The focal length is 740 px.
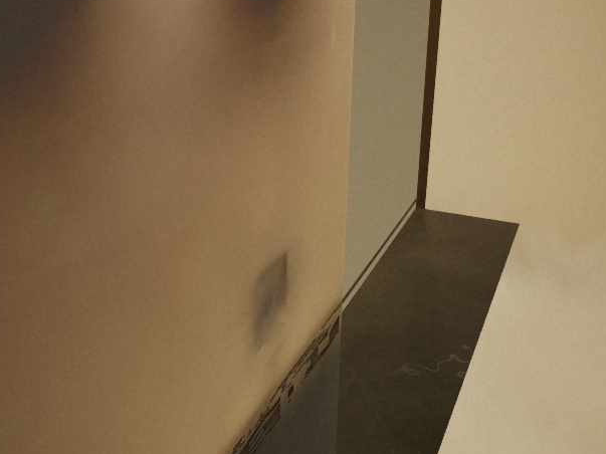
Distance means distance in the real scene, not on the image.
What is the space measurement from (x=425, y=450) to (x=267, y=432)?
1.377m

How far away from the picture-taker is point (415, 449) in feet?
7.473

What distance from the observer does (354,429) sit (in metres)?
2.360

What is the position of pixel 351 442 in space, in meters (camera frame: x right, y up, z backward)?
(0.150, -0.671, -2.304)

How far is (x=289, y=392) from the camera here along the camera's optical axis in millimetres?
1087

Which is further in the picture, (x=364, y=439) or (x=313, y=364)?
(x=364, y=439)

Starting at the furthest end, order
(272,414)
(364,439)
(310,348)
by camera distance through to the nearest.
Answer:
1. (364,439)
2. (310,348)
3. (272,414)

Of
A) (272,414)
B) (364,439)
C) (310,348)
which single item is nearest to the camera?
(272,414)

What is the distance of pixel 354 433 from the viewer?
92.24 inches

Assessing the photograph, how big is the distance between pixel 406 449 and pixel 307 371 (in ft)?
4.138

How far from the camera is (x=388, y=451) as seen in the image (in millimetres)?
2268

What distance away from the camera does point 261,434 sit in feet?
3.302

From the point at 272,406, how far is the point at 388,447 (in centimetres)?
136.3

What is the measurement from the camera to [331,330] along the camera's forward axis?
1.231 m

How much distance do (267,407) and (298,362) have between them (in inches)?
4.34

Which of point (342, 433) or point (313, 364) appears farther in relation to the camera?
point (342, 433)

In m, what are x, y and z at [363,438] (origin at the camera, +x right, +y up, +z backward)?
(0.189, -0.663, -2.322)

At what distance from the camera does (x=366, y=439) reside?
7.604ft

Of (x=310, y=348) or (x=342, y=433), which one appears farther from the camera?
(x=342, y=433)

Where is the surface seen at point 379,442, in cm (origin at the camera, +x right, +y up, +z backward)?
(23.8, -67.1, -230.5)

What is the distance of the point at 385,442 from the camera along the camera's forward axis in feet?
7.565

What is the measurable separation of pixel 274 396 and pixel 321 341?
0.591 ft

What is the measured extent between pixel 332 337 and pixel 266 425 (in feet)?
0.852
